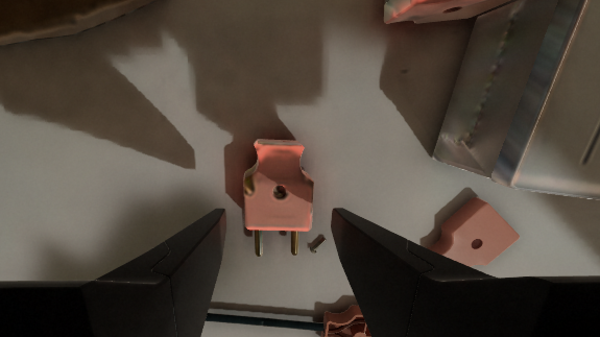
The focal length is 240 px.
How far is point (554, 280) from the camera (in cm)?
3.3
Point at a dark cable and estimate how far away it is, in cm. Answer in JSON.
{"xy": [282, 323], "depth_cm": 14.1}
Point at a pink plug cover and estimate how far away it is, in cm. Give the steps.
Location: (486, 231)
Edges: (450, 216), (491, 261)
Size in the image = sqrt((491 - 450)**2 + (261 - 216)**2) = 61 px
Actual size ~ 3.3 cm
Depth = focal length * actual size / size in the image = 240 * 3.3 / 61 = 13.0 cm
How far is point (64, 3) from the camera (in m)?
0.106
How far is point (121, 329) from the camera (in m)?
0.039
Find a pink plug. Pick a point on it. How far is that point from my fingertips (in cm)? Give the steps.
Where the fingertips would meet: pixel (279, 224), depth ~ 10.7 cm
Pink plug: pixel (267, 182), depth ~ 11.2 cm
Forward = object depth - fingertip depth = 11.2 - 10.7 = 0.5 cm
Right of the fingertips ~ -0.5 cm
Down from the fingertips ~ -1.6 cm
Distance = sqrt(forward**2 + right**2 + down**2) = sqrt(0.5**2 + (-0.5)**2 + (-1.6)**2) = 1.7 cm
